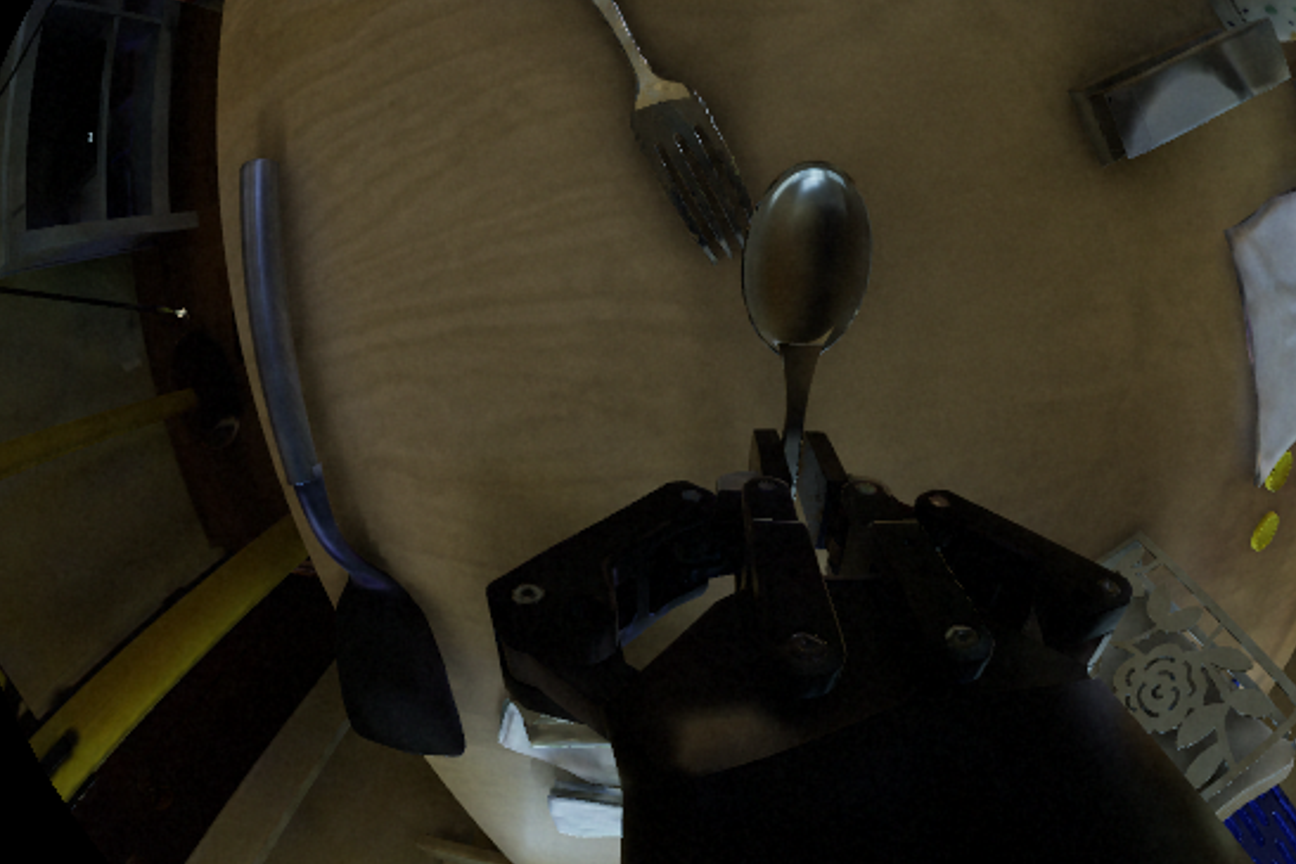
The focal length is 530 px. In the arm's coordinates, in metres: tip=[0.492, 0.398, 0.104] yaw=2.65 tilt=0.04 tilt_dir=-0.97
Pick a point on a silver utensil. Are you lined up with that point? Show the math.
Silver utensil: pixel (666, 105)
Spot straight below the gripper: (774, 412)
Error right in the image ~ -0.050 m
Error up in the image ~ 0.115 m
Image right, in the arm's axes = (cos(yaw), sin(yaw)) = (cos(2.65), sin(2.65)) = (-0.882, 0.472)
Image up, in the arm's axes = (-sin(yaw), cos(yaw)) = (-0.472, -0.882)
Move = error right * image right + error up * image up = -0.050 * (-0.882, 0.472) + 0.115 * (-0.472, -0.882) = (-0.010, -0.125) m
Goal = tip + move = (0.492, 0.398) + (-0.010, -0.125) = (0.482, 0.273) m
Distance to move = sqrt((-0.010)**2 + (-0.125)**2) = 0.125 m
Lined up (within 0.02 m)? 0.125 >= 0.02, so no
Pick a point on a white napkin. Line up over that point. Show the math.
White napkin: pixel (1290, 334)
Spot straight below the gripper: (774, 412)
Error right in the image ~ 0.329 m
Error up in the image ~ 0.072 m
Image right, in the arm's axes = (cos(yaw), sin(yaw)) = (cos(2.65), sin(2.65)) = (-0.882, 0.472)
Image up, in the arm's axes = (-sin(yaw), cos(yaw)) = (-0.472, -0.882)
Move = error right * image right + error up * image up = 0.329 * (-0.882, 0.472) + 0.072 * (-0.472, -0.882) = (-0.324, 0.092) m
Goal = tip + move = (0.492, 0.398) + (-0.324, 0.092) = (0.168, 0.490) m
Distance to move = sqrt((-0.324)**2 + 0.092**2) = 0.337 m
Lined up to begin with (within 0.02 m)? 0.337 >= 0.02, so no
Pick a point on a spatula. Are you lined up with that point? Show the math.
Spatula: pixel (377, 678)
Spot straight below the gripper: (774, 412)
Error right in the image ~ -0.212 m
Error up in the image ~ -0.184 m
Image right, in the arm's axes = (cos(yaw), sin(yaw)) = (cos(2.65), sin(2.65)) = (-0.882, 0.472)
Image up, in the arm's axes = (-sin(yaw), cos(yaw)) = (-0.472, -0.882)
Move = error right * image right + error up * image up = -0.212 * (-0.882, 0.472) + (-0.184) * (-0.472, -0.882) = (0.274, 0.062) m
Goal = tip + move = (0.492, 0.398) + (0.274, 0.062) = (0.766, 0.460) m
Distance to move = sqrt(0.274**2 + 0.062**2) = 0.281 m
Lined up (within 0.02 m)? 0.281 >= 0.02, so no
